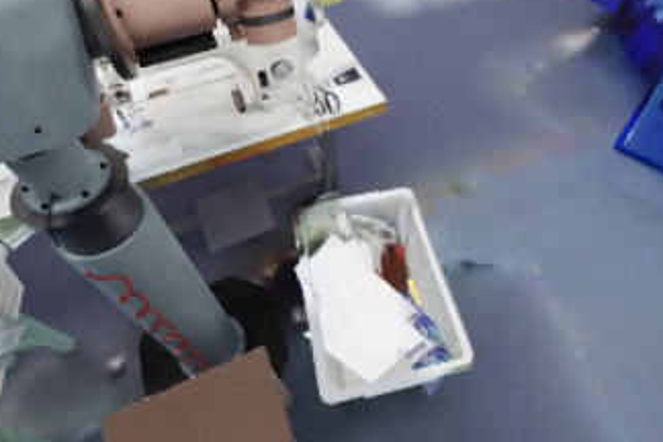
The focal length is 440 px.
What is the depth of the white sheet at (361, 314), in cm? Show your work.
Physical size ≈ 35.1 cm
Endpoints: (321, 240), (390, 366)
Apparent size = √((390 - 321)² + (366 - 240)²) = 144 px
Depth = focal length × physical size / apparent size = 440 × 35.1 / 144 = 107.2 cm
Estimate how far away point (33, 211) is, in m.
0.717
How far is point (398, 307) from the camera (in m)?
1.106
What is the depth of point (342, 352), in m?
1.010
